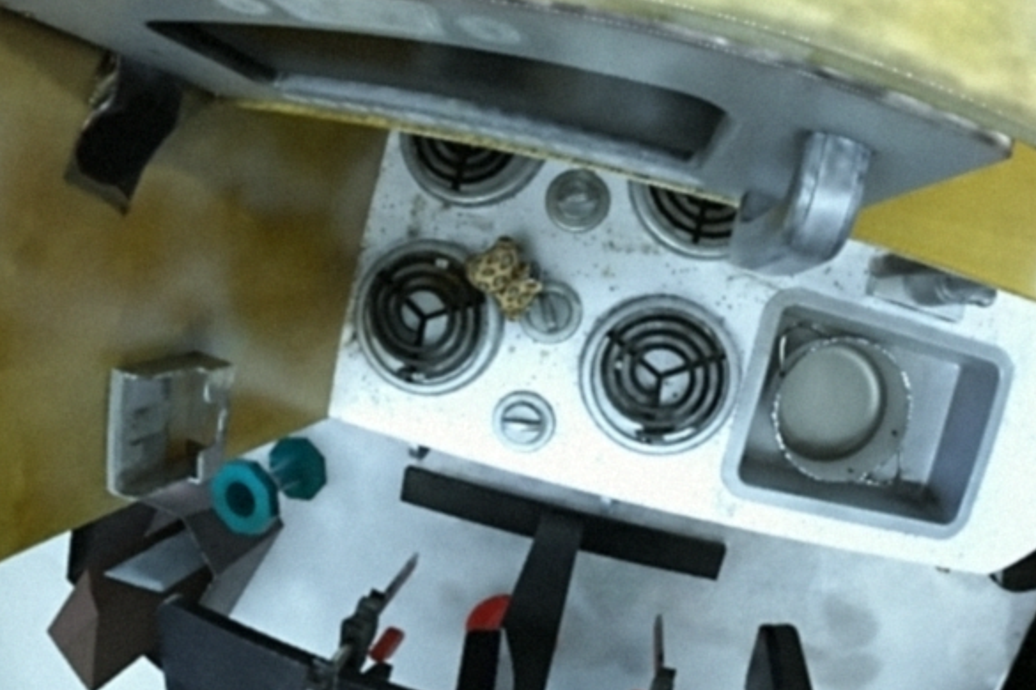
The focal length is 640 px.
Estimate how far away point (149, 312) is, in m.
0.279
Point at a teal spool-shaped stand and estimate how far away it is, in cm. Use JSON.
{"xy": [252, 501], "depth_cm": 100.1}
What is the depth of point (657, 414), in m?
0.525
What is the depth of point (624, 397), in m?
0.514
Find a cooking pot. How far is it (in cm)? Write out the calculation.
Position in the image: (838, 432)
Endpoints: (828, 481), (850, 336)
Span in pixels = √((850 − 828)² + (481 − 336)²) = 147 px
True span ≈ 13.1 cm
Distance from the camera = focal length × true span / span in pixels = 640 × 13.1 / 147 = 57.0 cm
